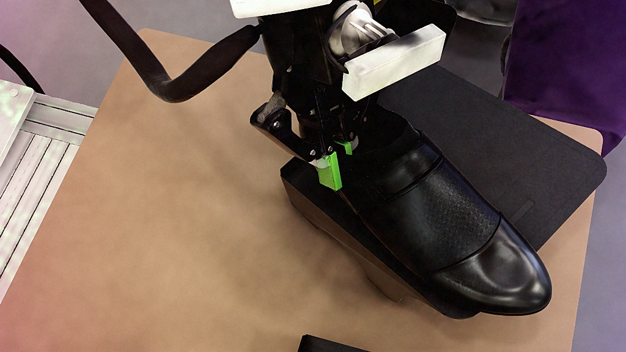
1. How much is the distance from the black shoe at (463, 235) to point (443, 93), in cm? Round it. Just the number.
20
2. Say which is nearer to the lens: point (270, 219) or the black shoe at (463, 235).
black shoe at (463, 235)
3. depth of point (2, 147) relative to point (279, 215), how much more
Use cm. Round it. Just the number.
20
